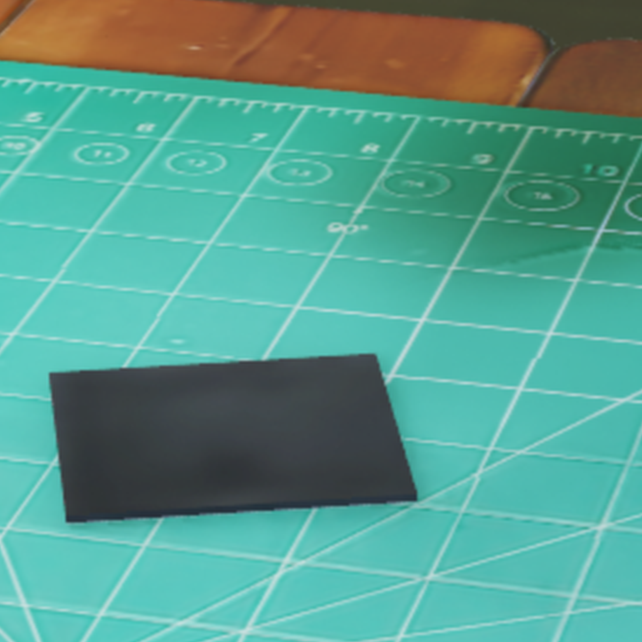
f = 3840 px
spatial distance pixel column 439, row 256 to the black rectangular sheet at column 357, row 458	9.6 cm
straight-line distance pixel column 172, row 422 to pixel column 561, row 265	10.7 cm
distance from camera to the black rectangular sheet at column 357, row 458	69.6 cm
